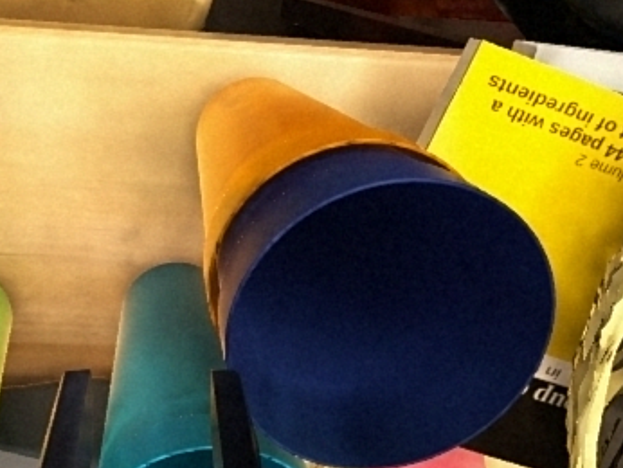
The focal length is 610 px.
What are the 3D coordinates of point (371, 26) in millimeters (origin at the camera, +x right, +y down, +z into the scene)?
(73, -271, 806)

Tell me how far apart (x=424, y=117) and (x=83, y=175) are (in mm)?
186

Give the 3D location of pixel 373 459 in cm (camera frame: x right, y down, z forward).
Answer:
(1.5, 6.2, 19.1)

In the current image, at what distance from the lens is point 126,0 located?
44.5 cm

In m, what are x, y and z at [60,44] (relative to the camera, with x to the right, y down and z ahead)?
(-0.123, -0.094, 0.276)

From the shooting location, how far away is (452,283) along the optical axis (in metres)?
0.218

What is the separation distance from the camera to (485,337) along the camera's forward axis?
7.98 inches

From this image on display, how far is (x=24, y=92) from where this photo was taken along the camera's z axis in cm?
28.0

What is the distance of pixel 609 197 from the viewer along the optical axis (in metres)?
0.317

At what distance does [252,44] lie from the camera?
1.007 feet

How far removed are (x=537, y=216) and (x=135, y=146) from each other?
0.635 ft

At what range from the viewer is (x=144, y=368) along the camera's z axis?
10.14 inches

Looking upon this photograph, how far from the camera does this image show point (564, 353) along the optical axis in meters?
0.349

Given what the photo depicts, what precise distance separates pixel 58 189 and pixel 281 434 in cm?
19.4

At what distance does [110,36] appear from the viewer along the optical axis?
283mm
